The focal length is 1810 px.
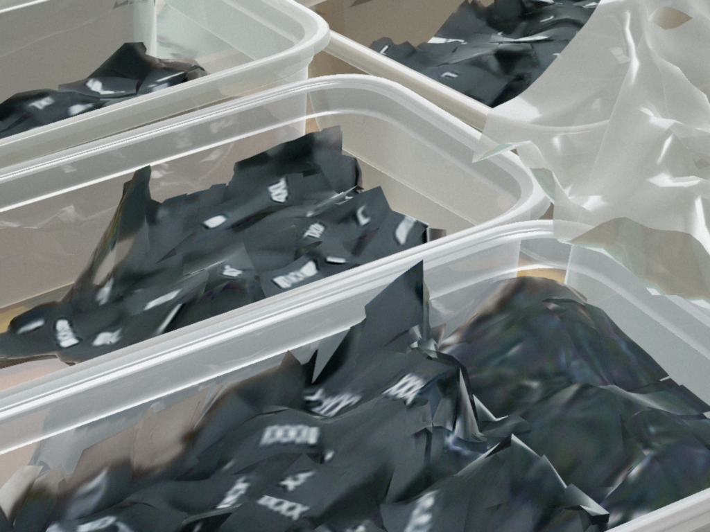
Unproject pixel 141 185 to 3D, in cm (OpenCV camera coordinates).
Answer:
(-5.7, -2.2, 48.6)

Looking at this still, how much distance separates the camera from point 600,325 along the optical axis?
40.7 centimetres

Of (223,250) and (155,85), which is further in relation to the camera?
(155,85)

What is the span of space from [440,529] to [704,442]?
0.06 metres

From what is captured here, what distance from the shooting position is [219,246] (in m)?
0.50

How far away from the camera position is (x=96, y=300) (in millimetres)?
498

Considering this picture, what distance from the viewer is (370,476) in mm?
374

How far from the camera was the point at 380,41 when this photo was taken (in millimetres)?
592

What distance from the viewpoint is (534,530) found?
35.4 centimetres

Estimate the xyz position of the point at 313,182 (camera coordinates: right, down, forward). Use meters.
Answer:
(-0.012, -0.024, 0.509)

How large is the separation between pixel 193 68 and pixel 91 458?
9.19 inches

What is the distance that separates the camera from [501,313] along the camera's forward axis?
41.9cm

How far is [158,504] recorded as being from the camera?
1.255 ft

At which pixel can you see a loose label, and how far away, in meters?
(568, 32), 0.596 meters

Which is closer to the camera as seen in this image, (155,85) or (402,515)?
(402,515)

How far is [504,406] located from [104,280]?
143 millimetres

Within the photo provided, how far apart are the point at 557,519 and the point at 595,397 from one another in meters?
0.04
